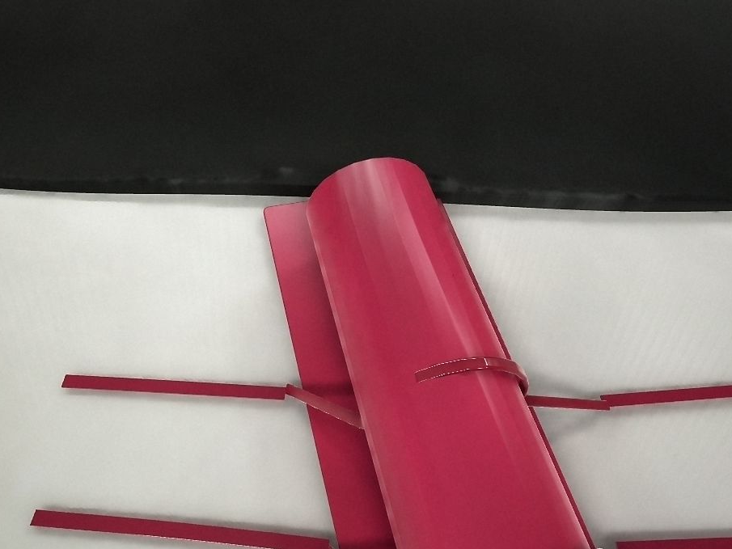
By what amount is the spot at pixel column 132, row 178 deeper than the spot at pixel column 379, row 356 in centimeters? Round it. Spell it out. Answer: four centimetres
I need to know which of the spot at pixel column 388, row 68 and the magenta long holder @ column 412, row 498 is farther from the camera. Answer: the spot at pixel column 388, row 68
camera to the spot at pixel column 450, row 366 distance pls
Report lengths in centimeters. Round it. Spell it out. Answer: eight centimetres
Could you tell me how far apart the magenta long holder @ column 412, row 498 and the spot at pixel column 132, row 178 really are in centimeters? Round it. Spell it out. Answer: ten centimetres
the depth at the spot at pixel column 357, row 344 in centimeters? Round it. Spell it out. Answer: nine centimetres
